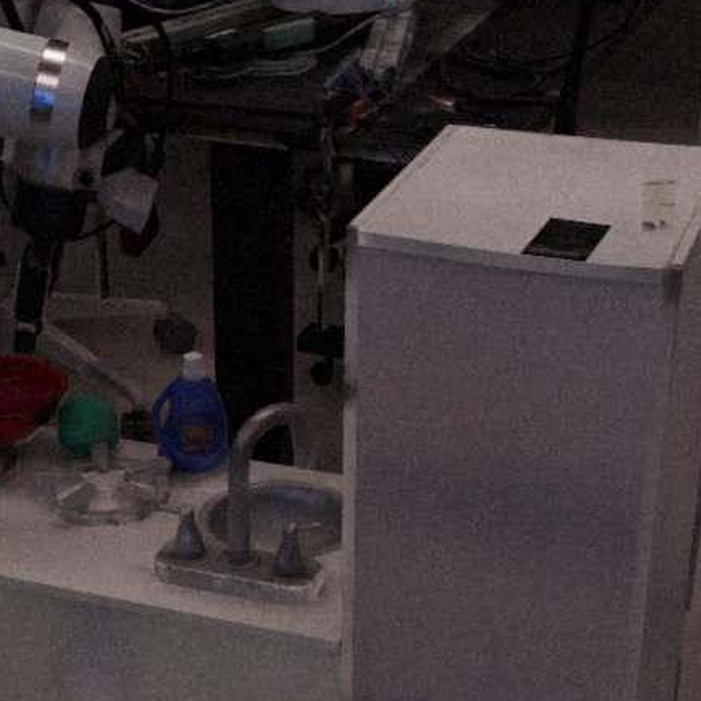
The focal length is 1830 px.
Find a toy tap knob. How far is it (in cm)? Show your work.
Pixel: (183, 549)
Endpoints: (175, 507), (195, 557)
Apparent size = √((195 − 175)² + (557 − 507)²) = 54 px
Physical size ≈ 5.0 cm
Distance = focal length × physical size / apparent size = 1830 × 5.0 / 54 = 169.4 cm
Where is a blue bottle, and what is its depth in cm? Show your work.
Pixel: (196, 419)
Endpoints: (182, 380), (198, 472)
Apparent size = √((198 − 182)² + (472 − 380)²) = 93 px
Physical size ≈ 9.7 cm
Distance = focal length × physical size / apparent size = 1830 × 9.7 / 93 = 190.9 cm
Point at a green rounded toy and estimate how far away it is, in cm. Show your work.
Pixel: (102, 422)
Endpoints: (57, 426), (118, 426)
Apparent size = 118 − 57 = 61 px
Physical size ≈ 6.3 cm
Distance = focal length × physical size / apparent size = 1830 × 6.3 / 61 = 189.0 cm
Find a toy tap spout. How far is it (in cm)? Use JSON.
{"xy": [237, 501], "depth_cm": 164.5}
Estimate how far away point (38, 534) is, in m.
1.78
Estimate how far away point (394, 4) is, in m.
2.10
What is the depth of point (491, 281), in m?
1.39
